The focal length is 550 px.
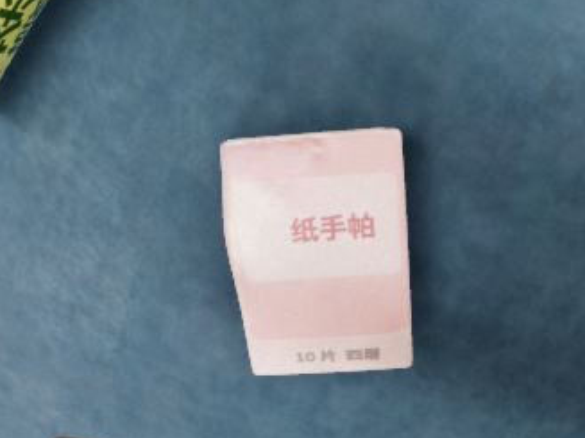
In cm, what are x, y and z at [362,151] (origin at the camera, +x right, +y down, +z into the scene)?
(1.9, -1.9, 14.9)

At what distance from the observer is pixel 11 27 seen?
0.465 ft

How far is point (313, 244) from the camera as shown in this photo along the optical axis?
15.8 cm

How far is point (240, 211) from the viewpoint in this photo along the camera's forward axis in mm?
157

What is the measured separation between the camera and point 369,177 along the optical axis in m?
0.15

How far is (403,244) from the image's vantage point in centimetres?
15.5

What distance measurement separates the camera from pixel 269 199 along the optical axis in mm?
155

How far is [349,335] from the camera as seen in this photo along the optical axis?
0.540 feet

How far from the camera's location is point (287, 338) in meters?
0.17

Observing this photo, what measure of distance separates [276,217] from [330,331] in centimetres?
4.0

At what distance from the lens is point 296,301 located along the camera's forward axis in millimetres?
163

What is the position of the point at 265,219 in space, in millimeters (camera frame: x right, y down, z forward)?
(-8, 0, 156)

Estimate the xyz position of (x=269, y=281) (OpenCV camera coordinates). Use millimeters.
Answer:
(-7, 19, 162)
